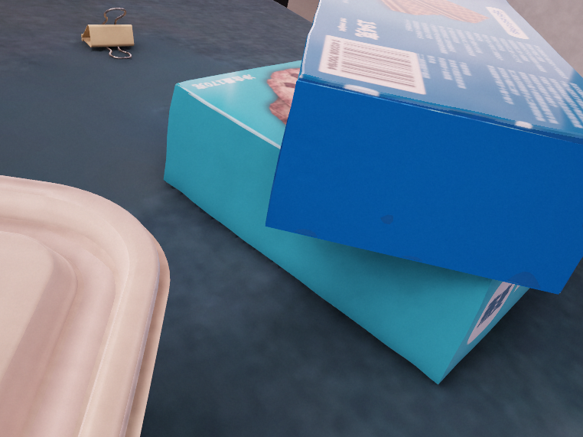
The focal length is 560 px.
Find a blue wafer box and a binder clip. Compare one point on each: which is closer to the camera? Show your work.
Blue wafer box: at (500, 152), depth ≈ 14.7 cm
Binder clip: at (94, 39), depth ≈ 39.4 cm
Compare the depths: 14.7 < 39.4
Closer: blue wafer box
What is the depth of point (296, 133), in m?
0.150
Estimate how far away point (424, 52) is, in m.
0.178
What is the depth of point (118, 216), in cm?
12.3
